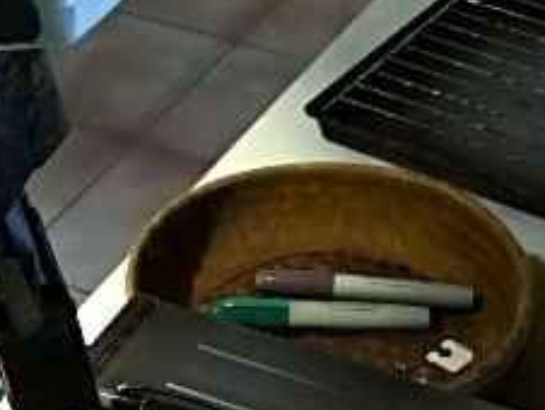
Looking through the camera, the spot at pixel (358, 343) is about 1.23 m away.
Along the camera's viewing axis, the spot at pixel (360, 288) is 1.24 m out.
For the spot at pixel (59, 136) versus the spot at pixel (442, 211), closer to the camera is the spot at pixel (59, 136).
The spot at pixel (442, 211) and the spot at pixel (360, 288) are 0.08 m apart.
The distance of the purple capped marker at (449, 295) from the green capped marker at (411, 317) is about 0.03 m.
The camera is separated from the purple capped marker at (449, 295) by 1.23 m.
